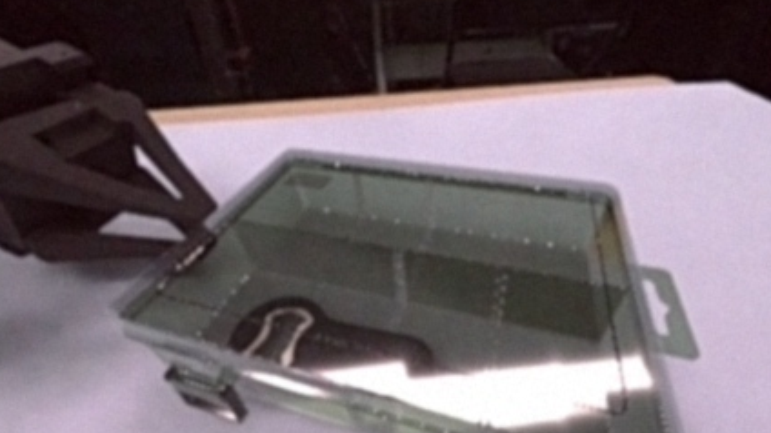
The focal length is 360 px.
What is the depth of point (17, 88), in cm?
16.2
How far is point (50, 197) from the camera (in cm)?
15.4
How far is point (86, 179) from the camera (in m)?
0.156
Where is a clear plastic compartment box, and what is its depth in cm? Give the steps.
Position in the image: (377, 273)
Opposite edges: (198, 224), (674, 391)
Size in the image = √((674 - 198)² + (391 - 224)²) = 504 px
Real size ≈ 19.7 cm
Depth = focal length × real size / size in the image = 360 × 19.7 / 504 = 14.1 cm
